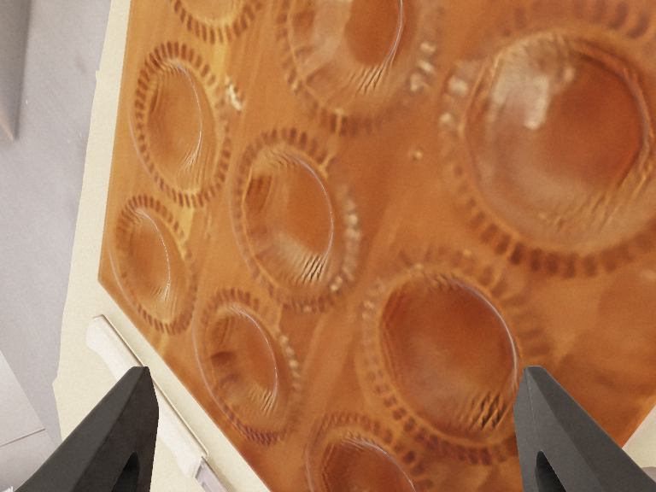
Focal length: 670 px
Q1. Range to pixel (357,444), in cm?
A1. Roughly 22 cm

Q2. Is pixel (453,401) more than 10 cm from where the picture was taken? Yes or no?
A2. Yes

Q3. What is the depth value of pixel (62,206), in cm?
A3. Roughly 39 cm

Q4. Please verify whether the lens is less than 6.9 cm from pixel (458,119). Yes or no?
A4. No

Q5. How far off is pixel (366,395) from whoever took this picture, in cm?
A5. Roughly 21 cm

Q6. Check whether the distance from the camera to pixel (565,272) is below 8 cm. Yes or no?
A6. No

Q7. Quick one: depth of pixel (477,182), in cm?
A7. Roughly 16 cm

